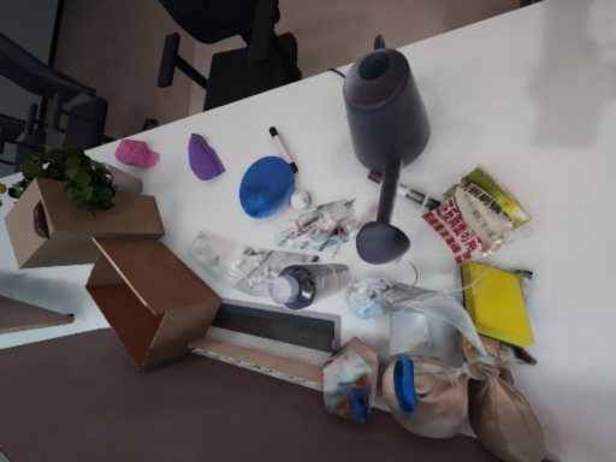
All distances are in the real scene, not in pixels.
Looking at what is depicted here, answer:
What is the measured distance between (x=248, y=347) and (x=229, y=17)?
134.8cm

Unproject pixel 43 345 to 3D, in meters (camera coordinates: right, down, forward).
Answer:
(-0.686, 0.298, 0.604)

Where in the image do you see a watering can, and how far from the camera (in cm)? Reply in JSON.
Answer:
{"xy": [385, 146], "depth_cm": 37.6}

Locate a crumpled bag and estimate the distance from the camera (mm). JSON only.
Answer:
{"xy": [349, 385], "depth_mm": 368}

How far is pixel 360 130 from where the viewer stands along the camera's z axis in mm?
361

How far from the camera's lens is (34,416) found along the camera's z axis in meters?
0.350

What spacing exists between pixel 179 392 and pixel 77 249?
1.541ft

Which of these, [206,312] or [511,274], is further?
[206,312]

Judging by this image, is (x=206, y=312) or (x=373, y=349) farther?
(x=206, y=312)

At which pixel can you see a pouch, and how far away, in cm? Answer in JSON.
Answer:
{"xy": [416, 386], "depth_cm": 30.4}

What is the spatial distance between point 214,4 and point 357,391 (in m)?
1.455

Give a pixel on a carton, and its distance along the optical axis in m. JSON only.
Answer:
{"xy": [45, 225], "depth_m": 0.512}

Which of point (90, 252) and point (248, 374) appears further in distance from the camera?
point (90, 252)

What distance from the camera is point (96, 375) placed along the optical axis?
0.470m

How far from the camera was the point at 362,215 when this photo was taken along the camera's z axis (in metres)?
0.466

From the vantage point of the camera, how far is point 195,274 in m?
0.647

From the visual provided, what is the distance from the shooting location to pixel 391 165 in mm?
383

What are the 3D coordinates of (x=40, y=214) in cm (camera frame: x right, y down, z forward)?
(-59.0, -3.6, 51.2)

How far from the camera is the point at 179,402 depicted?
0.397 meters

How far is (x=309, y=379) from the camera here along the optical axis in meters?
0.431

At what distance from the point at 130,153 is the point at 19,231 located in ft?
1.126
